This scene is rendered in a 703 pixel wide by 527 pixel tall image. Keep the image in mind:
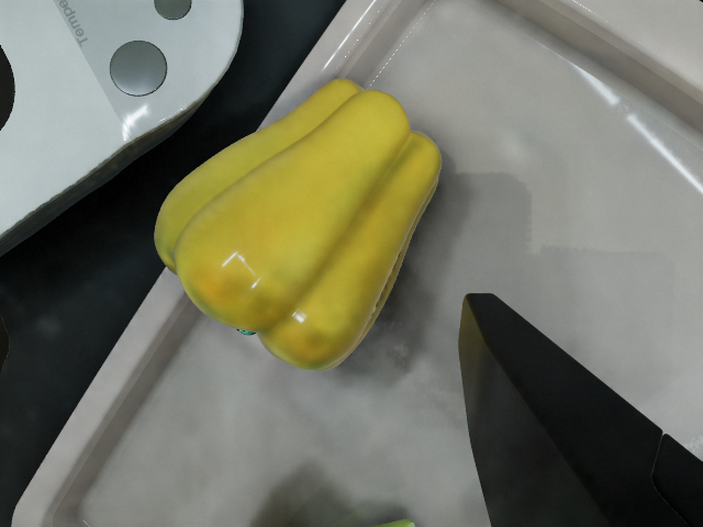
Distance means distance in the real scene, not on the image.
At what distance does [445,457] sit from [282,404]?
45 millimetres

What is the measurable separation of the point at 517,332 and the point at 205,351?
112mm

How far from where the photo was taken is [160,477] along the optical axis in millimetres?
176

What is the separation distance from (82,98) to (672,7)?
12.6cm

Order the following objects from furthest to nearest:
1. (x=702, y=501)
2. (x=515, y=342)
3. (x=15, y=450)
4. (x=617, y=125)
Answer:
(x=15, y=450), (x=617, y=125), (x=515, y=342), (x=702, y=501)

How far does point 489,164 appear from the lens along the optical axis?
0.481 feet

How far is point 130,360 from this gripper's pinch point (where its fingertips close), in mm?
84

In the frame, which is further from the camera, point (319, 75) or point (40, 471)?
point (40, 471)

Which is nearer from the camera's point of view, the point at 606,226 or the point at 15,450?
the point at 606,226

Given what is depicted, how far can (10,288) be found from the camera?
7.28 inches

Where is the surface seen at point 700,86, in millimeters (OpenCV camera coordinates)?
(71, -36, 126)

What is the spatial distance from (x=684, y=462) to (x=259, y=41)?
14.0cm

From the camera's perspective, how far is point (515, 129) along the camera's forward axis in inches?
5.68

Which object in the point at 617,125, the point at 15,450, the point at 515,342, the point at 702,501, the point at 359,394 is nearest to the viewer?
the point at 702,501

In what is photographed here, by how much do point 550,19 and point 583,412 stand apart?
105mm

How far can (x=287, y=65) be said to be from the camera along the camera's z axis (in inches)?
6.24

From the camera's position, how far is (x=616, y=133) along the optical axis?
0.139 m

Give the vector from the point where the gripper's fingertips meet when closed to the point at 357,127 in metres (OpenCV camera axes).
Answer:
(0.019, -0.035, 0.026)

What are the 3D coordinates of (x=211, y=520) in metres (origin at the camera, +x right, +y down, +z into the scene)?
(-0.040, 0.073, 0.174)

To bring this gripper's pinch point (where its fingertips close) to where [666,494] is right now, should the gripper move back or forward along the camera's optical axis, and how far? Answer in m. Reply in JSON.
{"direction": "back", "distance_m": 0.042}

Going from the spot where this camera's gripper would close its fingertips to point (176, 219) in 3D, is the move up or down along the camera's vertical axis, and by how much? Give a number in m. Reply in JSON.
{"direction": "up", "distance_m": 0.017}

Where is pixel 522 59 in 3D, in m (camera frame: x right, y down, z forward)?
(0.040, -0.047, 0.143)

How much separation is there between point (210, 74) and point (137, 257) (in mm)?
63

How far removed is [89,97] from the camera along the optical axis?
0.442ft

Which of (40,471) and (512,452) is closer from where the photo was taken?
(512,452)

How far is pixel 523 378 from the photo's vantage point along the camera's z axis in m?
0.066

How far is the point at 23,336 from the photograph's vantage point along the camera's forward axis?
7.31 inches
